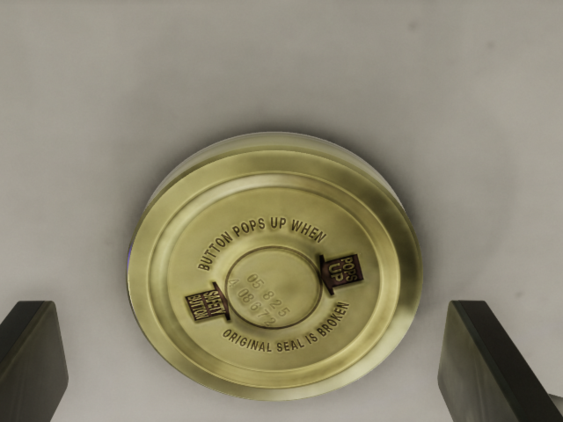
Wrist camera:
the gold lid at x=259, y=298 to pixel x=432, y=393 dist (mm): 60
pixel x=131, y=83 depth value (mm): 110
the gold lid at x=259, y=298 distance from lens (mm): 120
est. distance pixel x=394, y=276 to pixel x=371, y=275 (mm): 5
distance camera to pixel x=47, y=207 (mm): 121
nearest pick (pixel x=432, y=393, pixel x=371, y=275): pixel x=371, y=275
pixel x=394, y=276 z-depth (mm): 117
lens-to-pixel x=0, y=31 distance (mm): 106
